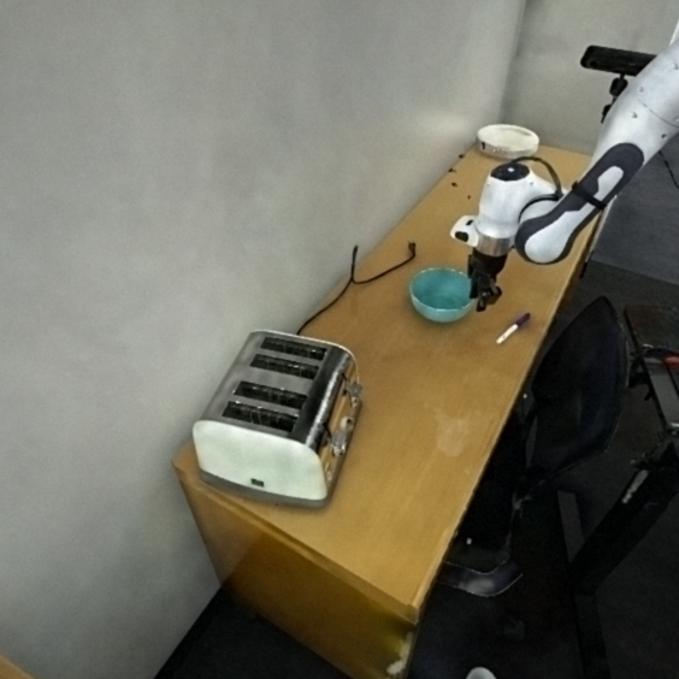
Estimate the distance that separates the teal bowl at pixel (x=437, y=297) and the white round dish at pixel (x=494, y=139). 1.00 m
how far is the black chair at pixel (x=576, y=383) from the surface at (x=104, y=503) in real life 1.05 m
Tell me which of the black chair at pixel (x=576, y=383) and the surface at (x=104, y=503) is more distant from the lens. the black chair at pixel (x=576, y=383)
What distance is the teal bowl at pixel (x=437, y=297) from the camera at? 1.43 m
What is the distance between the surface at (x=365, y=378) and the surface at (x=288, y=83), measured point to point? 0.64 m
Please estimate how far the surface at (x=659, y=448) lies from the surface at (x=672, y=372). 0.19 m
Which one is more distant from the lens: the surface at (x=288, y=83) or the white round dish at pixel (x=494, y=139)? the white round dish at pixel (x=494, y=139)
